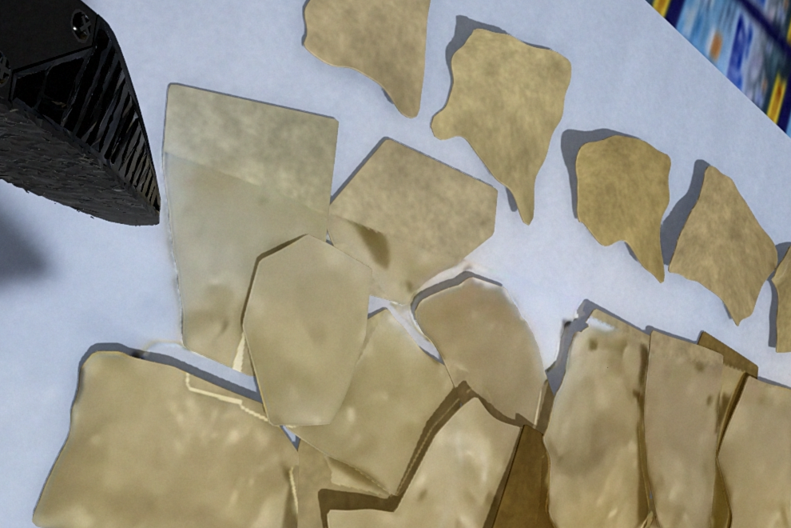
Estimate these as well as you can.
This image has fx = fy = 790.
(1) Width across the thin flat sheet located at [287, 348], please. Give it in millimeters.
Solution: About 54 millimeters
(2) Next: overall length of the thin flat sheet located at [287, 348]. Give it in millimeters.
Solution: About 83 millimeters
